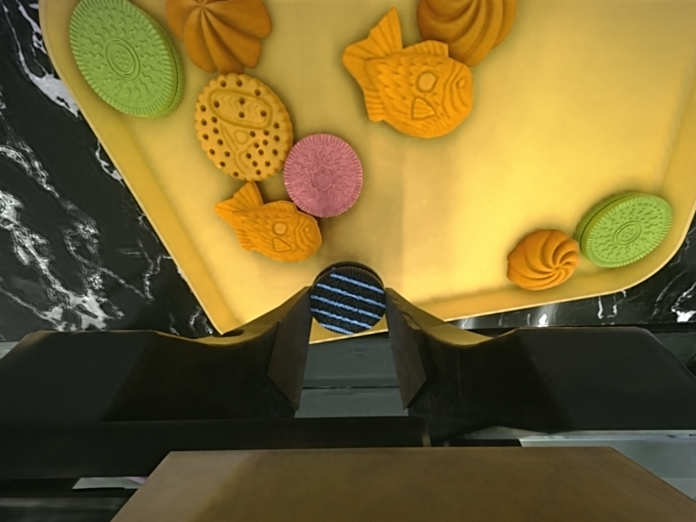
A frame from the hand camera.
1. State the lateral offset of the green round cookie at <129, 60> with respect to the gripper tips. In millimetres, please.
left by 102
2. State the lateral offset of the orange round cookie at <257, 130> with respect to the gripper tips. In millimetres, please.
left by 46
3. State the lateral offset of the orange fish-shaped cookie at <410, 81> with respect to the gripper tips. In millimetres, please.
right by 29
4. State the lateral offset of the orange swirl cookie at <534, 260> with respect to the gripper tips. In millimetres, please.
right by 114
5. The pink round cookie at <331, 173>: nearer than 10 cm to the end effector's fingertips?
Yes.
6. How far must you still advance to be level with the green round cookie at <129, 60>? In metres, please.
0.062
